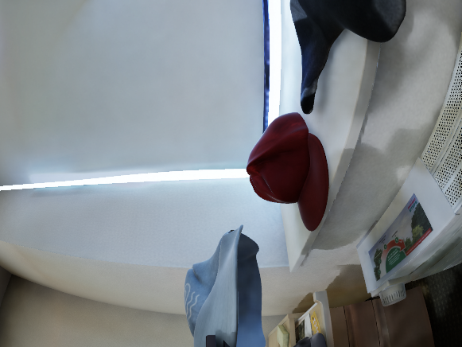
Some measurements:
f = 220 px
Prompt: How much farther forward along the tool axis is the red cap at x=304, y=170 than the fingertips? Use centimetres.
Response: The axial distance from the jaws to the red cap at x=304, y=170 is 22 centimetres.

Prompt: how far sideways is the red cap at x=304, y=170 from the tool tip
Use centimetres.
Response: The left/right displacement of the red cap at x=304, y=170 relative to the tool tip is 17 centimetres right.

